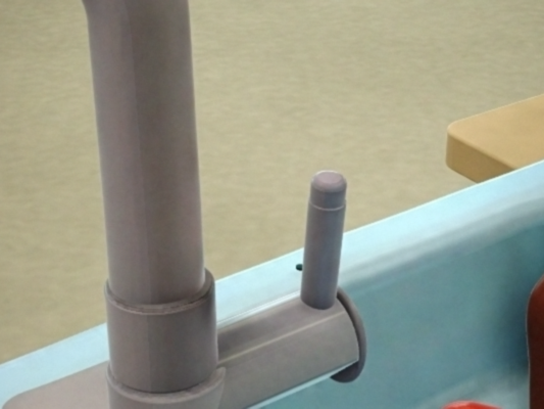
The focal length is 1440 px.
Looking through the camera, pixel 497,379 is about 49.0cm away.
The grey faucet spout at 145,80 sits 27.6cm from the camera.
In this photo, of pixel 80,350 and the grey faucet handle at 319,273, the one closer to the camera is the grey faucet handle at 319,273.
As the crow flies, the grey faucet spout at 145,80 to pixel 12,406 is 12.6cm.
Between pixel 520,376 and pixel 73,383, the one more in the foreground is pixel 73,383.
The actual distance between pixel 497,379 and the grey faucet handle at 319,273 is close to 18.3cm.
